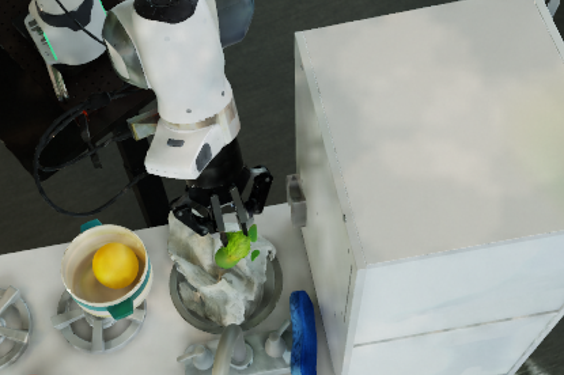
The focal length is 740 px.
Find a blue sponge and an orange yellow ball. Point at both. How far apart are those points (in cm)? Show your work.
Blue sponge: at (302, 317), depth ≈ 97.2 cm
Orange yellow ball: at (113, 265), depth ≈ 101.5 cm
Difference in the image plane ≈ 26.2 cm
Depth difference = 101.5 - 97.2 = 4.3 cm
Distance = √(difference in the image plane² + depth difference²) = √(26.2² + 4.3²) = 26.6 cm
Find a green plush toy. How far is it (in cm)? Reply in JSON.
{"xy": [233, 249], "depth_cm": 97.4}
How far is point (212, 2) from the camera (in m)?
0.840
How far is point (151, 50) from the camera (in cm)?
76.3
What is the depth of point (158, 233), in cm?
112.9
